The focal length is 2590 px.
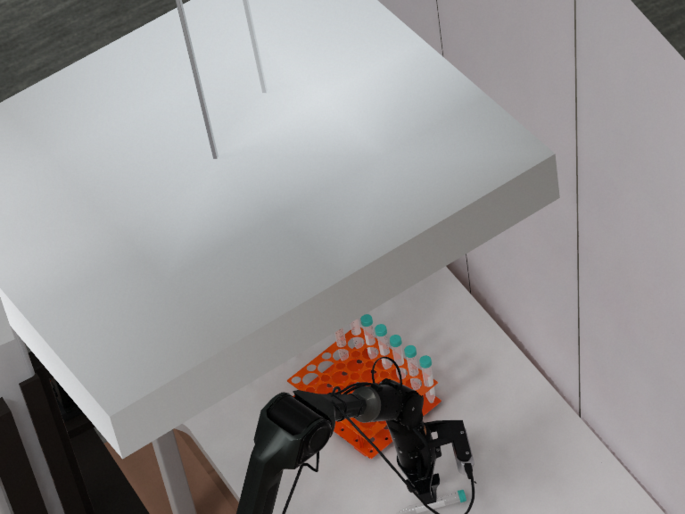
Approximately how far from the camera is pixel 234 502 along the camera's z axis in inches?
211.73

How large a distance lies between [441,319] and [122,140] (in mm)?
2123

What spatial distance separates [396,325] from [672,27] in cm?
183.6

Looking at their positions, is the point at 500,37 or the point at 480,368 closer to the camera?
the point at 500,37

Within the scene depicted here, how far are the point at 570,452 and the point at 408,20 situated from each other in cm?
78.3

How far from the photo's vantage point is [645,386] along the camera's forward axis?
4.143 metres

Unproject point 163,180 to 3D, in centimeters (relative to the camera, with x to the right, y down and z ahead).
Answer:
(-17.3, -7.4, 251.4)

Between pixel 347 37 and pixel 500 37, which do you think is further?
pixel 500 37

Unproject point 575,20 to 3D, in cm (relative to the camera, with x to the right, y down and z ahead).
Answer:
(34.5, -35.0, 383.7)

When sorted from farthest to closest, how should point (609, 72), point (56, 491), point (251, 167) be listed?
point (56, 491)
point (609, 72)
point (251, 167)

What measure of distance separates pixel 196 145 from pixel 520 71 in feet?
5.282

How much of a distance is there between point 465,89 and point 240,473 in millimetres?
2003

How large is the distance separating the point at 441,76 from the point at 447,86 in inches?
0.64

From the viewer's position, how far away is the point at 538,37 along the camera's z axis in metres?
3.973

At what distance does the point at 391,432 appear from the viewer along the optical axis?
4.185 m

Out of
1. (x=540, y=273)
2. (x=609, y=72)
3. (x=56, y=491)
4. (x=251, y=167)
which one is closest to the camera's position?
(x=251, y=167)

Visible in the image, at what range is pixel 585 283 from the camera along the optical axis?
4.197 meters

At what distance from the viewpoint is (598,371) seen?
4296 millimetres

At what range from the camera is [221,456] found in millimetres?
4484

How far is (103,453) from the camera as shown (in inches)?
176.10

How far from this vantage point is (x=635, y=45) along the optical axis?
3.659 m

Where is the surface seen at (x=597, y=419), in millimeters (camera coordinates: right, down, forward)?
(431, 276, 4390)

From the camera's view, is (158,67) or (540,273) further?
(540,273)
